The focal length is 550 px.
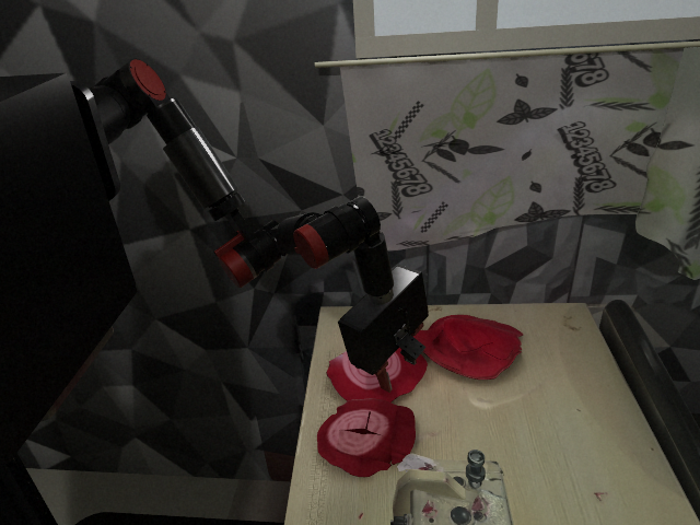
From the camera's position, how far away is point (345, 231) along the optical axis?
0.655 m

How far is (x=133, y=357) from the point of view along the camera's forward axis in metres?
1.492

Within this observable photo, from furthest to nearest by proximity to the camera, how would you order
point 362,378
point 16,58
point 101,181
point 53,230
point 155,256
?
point 155,256
point 16,58
point 362,378
point 101,181
point 53,230

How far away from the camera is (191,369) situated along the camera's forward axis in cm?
149.3

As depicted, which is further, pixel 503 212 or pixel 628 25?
pixel 503 212

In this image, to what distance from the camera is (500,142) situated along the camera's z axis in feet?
3.512

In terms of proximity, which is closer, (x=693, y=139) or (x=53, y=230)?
(x=53, y=230)

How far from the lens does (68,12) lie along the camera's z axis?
40.65 inches

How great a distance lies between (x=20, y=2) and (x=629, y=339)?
1306mm

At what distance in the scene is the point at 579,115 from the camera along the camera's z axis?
3.378 feet

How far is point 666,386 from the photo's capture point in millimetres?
884

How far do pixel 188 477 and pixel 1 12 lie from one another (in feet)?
4.492

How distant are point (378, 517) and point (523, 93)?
2.509 feet

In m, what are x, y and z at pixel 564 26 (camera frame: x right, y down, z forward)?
(0.372, -0.408, 0.958)

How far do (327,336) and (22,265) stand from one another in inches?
24.58

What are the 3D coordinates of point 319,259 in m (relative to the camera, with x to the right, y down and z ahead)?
(-0.036, -0.003, 0.647)

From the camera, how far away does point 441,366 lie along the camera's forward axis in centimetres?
98.4

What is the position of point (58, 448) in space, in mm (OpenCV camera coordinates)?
(-933, 597, 1740)

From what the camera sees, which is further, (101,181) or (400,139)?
(400,139)

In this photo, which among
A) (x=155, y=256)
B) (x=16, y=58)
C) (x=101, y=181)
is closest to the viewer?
(x=101, y=181)

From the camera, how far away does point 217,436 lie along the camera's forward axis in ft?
5.349

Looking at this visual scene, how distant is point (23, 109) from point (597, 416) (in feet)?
2.878

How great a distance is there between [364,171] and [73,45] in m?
0.621
